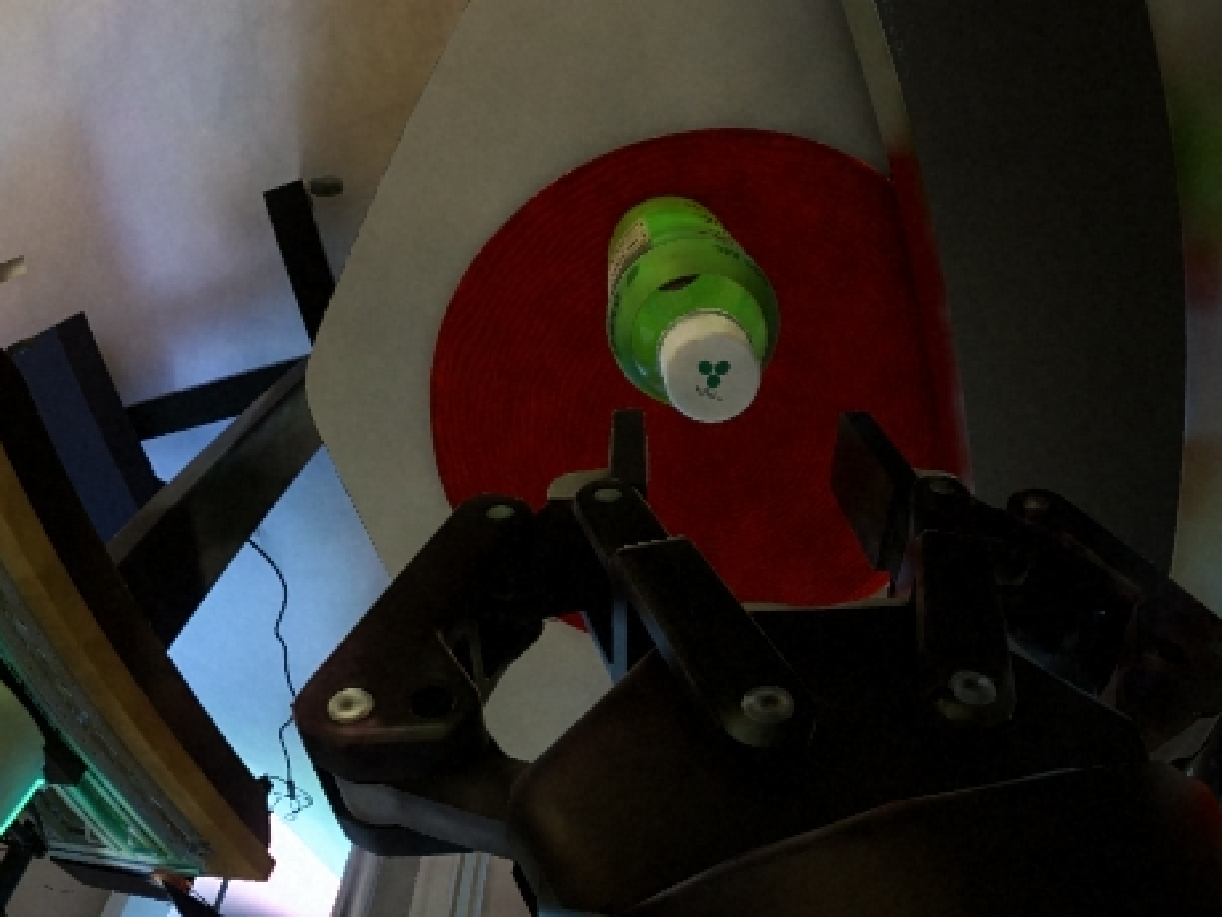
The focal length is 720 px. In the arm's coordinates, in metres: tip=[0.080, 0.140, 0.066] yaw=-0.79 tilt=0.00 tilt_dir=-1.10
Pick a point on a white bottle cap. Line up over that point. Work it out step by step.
White bottle cap: at (718, 368)
Where the gripper would land: (715, 376)
Error right in the image ≈ 0.001 m
Error up in the image ≈ 0.003 m
Image right, in the arm's axes = (cos(yaw), sin(yaw)) = (cos(-0.79), sin(-0.79)) = (0.704, -0.710)
Image up, in the arm's axes = (-sin(yaw), cos(yaw)) = (0.710, 0.704)
Move = error right × image right + error up × image up = 0.001 × (0.704, -0.710) + 0.003 × (0.710, 0.704) = (0.003, 0.001) m
New position = tip + move = (0.080, 0.140) + (0.003, 0.001) = (0.083, 0.141) m
Distance to move = √(0.003² + 0.001²) = 0.003 m
Lined up already (within 0.02 m)? 0.003 < 0.02, so yes
